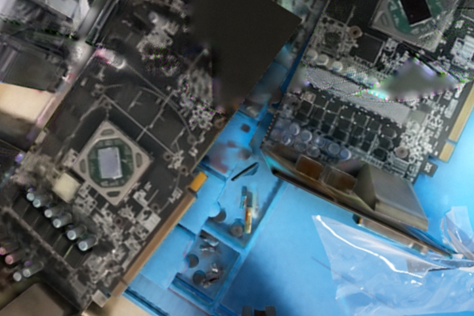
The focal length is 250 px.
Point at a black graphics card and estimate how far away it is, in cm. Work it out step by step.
Pixel: (172, 104)
Opposite edges: (43, 127), (179, 220)
Span in the image = sqrt((179 - 43)^2 + (220 - 127)^2) = 165 px
Actual span: about 11.0 cm
Distance = focal length * actual span / span in the image = 250 * 11.0 / 165 = 16.7 cm
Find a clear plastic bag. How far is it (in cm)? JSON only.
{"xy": [371, 270], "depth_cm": 15.6}
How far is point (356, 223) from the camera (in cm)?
12.4
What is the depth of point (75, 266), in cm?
15.4
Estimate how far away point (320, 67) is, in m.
0.15
